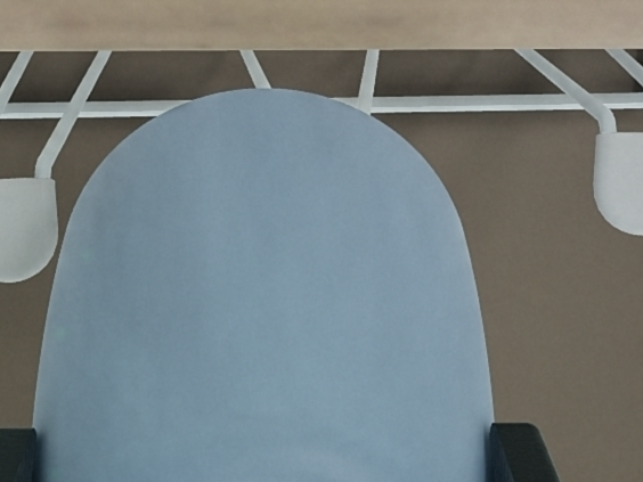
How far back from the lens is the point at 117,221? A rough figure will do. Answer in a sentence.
Relative to the camera, the point at 117,221 sits at a depth of 21 cm.
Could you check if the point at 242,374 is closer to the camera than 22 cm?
yes
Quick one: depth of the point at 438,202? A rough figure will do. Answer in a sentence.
In camera coordinates, the point at 438,202 has a depth of 23 cm.
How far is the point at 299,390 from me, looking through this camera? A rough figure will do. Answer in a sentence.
The z-distance from the camera to the point at 299,390 is 16 cm.
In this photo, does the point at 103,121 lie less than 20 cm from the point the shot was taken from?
no
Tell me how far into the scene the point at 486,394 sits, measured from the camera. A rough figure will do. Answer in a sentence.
Relative to the camera, the point at 486,394 sits at a depth of 19 cm.
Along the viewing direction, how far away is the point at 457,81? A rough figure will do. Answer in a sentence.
From the viewpoint of this photo, the point at 457,81 is 46 cm away.
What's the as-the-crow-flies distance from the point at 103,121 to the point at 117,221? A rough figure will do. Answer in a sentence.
The Euclidean distance from the point at 103,121 to the point at 117,221 measures 26 cm.
